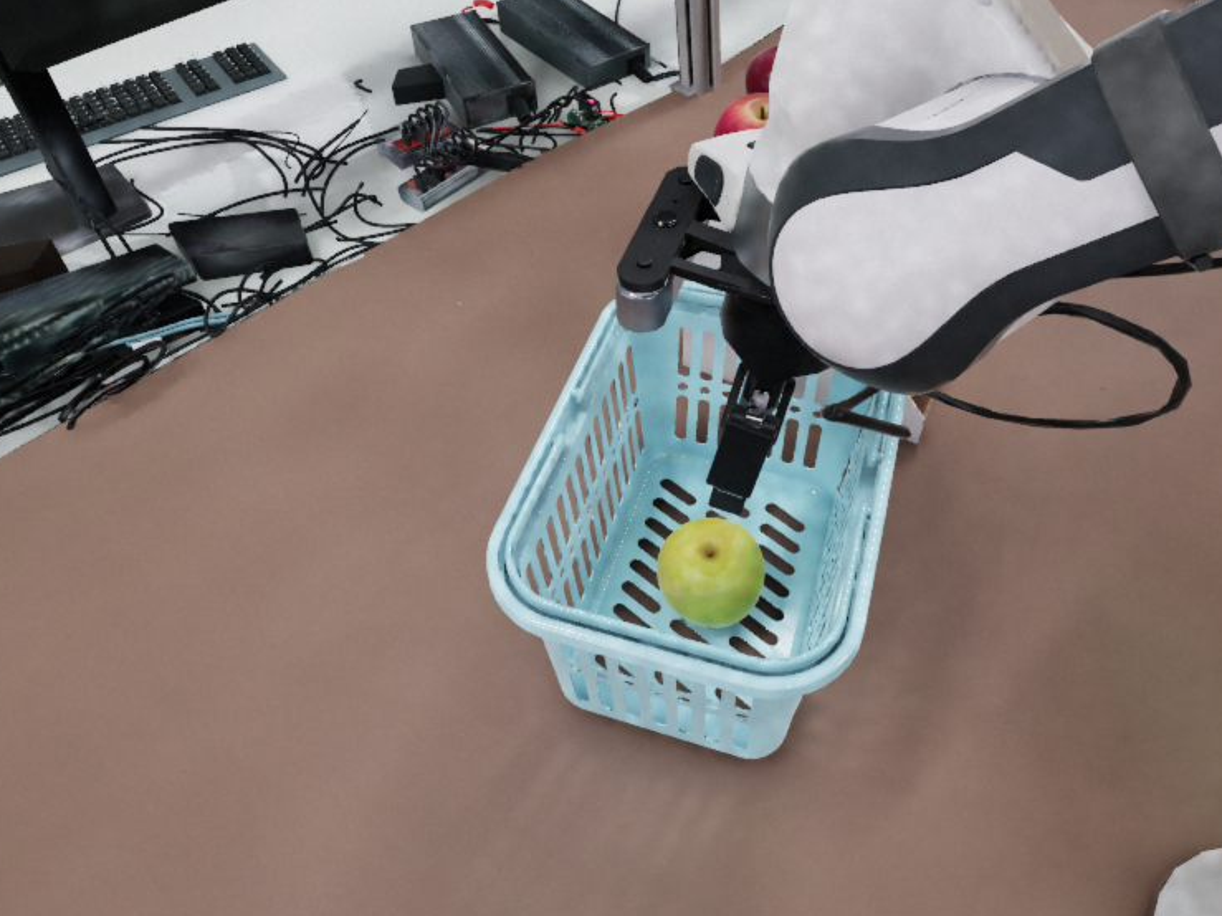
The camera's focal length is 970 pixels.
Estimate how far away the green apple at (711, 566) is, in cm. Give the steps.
True span ≈ 8.3 cm
Edges: (711, 517), (711, 628)
Span in pixels = 628 - 517 = 111 px
Depth = focal length * true span / span in pixels = 970 * 8.3 / 111 = 72.5 cm
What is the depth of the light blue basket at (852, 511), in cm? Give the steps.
True span ≈ 24.1 cm
Edges: (537, 442), (867, 607)
Span in pixels = sqrt((867 - 537)^2 + (607 - 442)^2) = 369 px
Depth = focal length * true span / span in pixels = 970 * 24.1 / 369 = 63.4 cm
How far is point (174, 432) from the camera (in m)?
0.938
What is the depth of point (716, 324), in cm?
77.3
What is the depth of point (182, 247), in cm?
109.4
